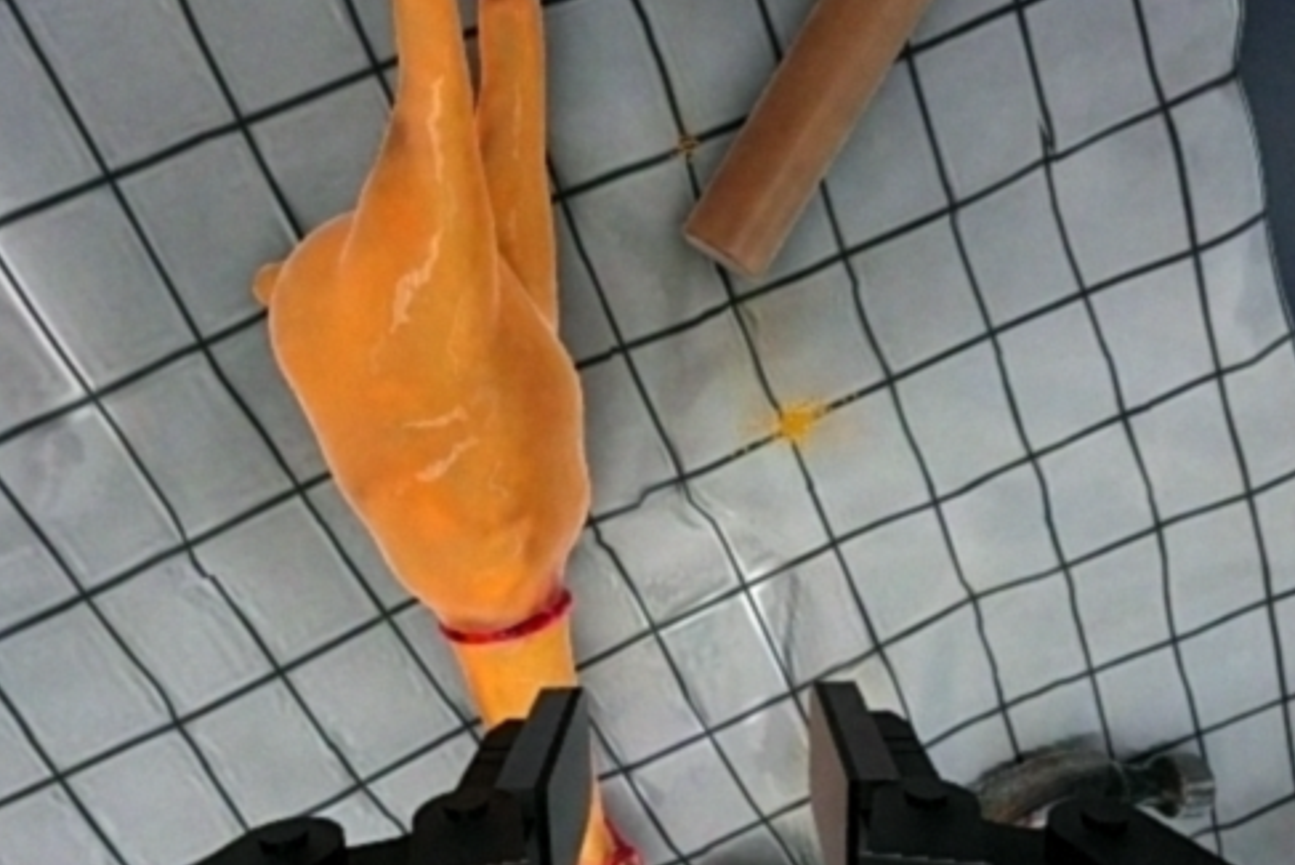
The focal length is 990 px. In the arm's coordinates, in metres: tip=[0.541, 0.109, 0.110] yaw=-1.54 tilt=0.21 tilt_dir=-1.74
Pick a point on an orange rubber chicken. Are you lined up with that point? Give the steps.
Orange rubber chicken: at (458, 347)
Going straight down, the gripper lands at: (591, 507)
Gap right in the picture ~ -0.034 m
Gap up in the picture ~ 0.055 m
Picture right, in the arm's axes = (cos(yaw), sin(yaw)) = (cos(-1.54), sin(-1.54)) = (0.031, -1.000)
Picture up, in the arm's axes = (-sin(yaw), cos(yaw)) = (1.000, 0.031)
Move = gap right * picture right + gap up * picture up = -0.034 * (0.031, -1.000) + 0.055 * (1.000, 0.031) = (0.054, 0.036) m
Goal = tip + move = (0.541, 0.109) + (0.054, 0.036) = (0.595, 0.145) m
Length of the move = sqrt(0.054**2 + 0.036**2) = 0.065 m
Lined up (within 0.02 m)? 0.065 >= 0.02, so no
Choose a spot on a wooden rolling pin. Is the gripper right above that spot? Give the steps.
Wooden rolling pin: at (830, 94)
Going straight down, the gripper lands at: (591, 507)
Gap right in the picture ~ 0.071 m
Gap up in the picture ~ 0.118 m
Picture right, in the arm's axes = (cos(yaw), sin(yaw)) = (cos(-1.54), sin(-1.54)) = (0.031, -1.000)
Picture up, in the arm's axes = (-sin(yaw), cos(yaw)) = (1.000, 0.031)
Move = gap right * picture right + gap up * picture up = 0.071 * (0.031, -1.000) + 0.118 * (1.000, 0.031) = (0.120, -0.067) m
Goal = tip + move = (0.541, 0.109) + (0.120, -0.067) = (0.661, 0.042) m
Length of the move = sqrt(0.120**2 + (-0.067)**2) = 0.137 m
Lined up (within 0.02 m)? 0.137 >= 0.02, so no
